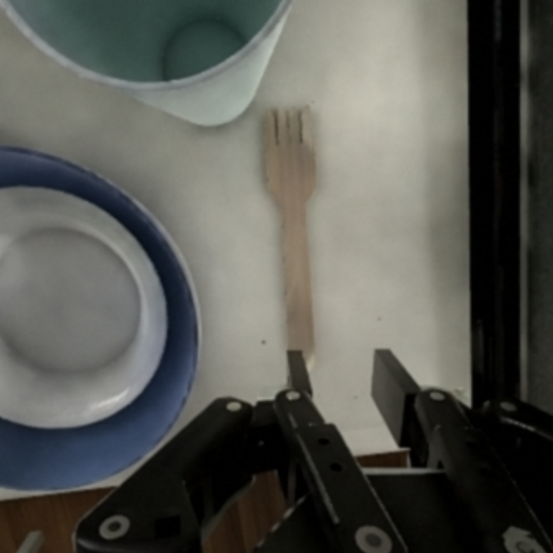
I need to line up with the wooden disposable fork at 300,169. How far sideways (inches)? Return JSON. Positive means right. -> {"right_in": -0.4}
Which way should you move, and how far in each direction, so you point directly at point 197,395 (inches)? Return JSON. Use signs: + is right and down. -> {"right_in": -3.0, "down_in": 2.3}
Is the fingertip distance to point 12,159 shorter than 10 inches? Return JSON. -> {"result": true}
